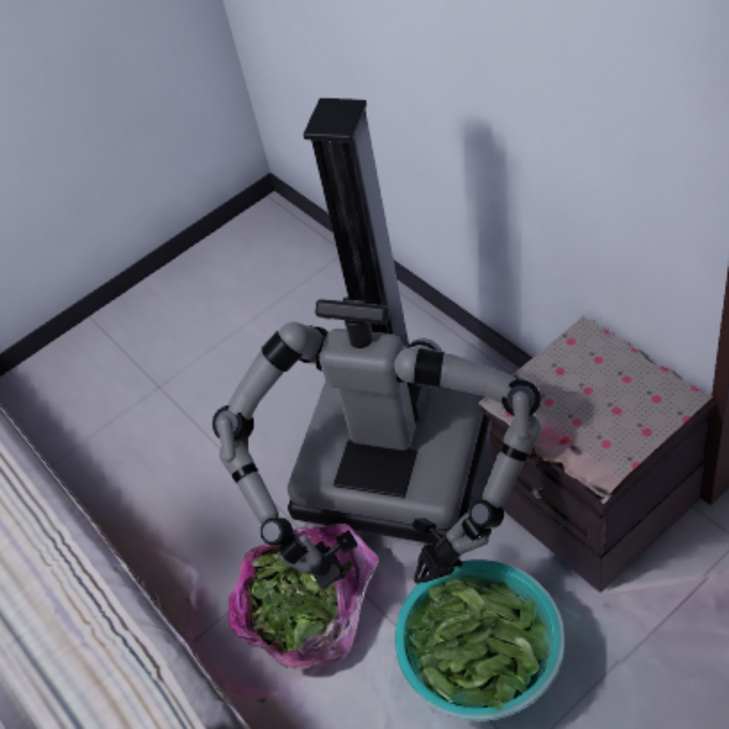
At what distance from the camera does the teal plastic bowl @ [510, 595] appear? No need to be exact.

approx. 2.8 meters

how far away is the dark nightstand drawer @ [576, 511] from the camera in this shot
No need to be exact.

approx. 2.7 meters

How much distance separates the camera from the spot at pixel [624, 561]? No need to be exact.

approx. 2.9 meters

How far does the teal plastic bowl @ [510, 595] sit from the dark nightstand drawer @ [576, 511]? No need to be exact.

approx. 0.3 meters

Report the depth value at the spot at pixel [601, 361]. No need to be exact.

approx. 2.8 meters

